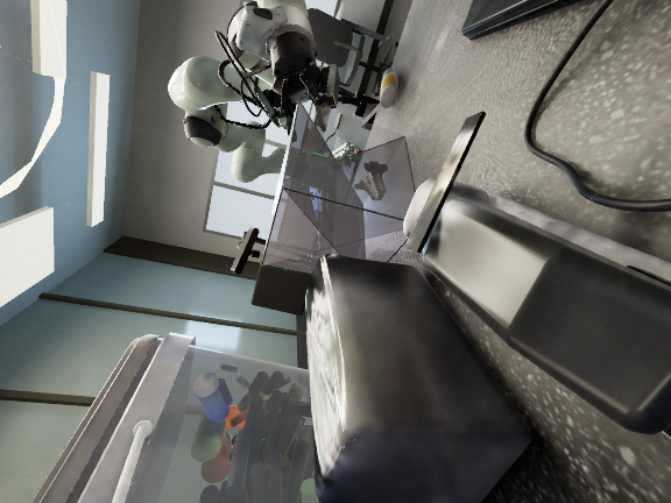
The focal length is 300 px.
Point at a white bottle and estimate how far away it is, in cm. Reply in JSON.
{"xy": [390, 91], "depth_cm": 47.8}
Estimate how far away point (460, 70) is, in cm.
31.4
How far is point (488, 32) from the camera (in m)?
0.270
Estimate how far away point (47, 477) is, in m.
0.199
